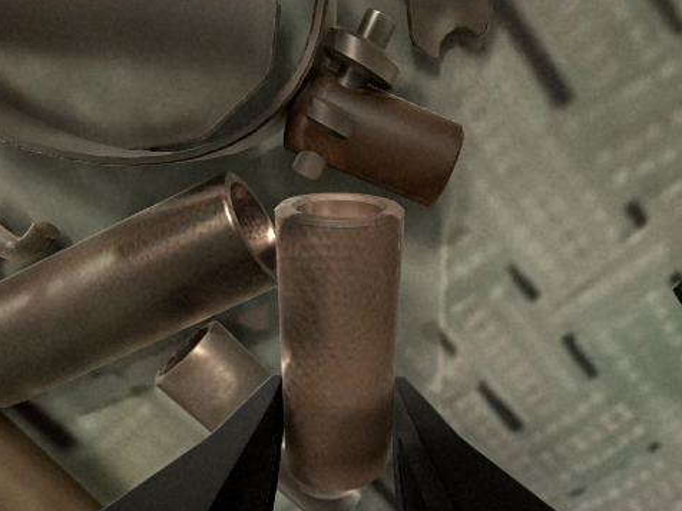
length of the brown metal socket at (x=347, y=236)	0.07 m
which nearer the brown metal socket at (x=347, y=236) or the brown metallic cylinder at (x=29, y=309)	the brown metal socket
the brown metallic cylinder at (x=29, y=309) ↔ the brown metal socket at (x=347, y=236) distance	0.10 m
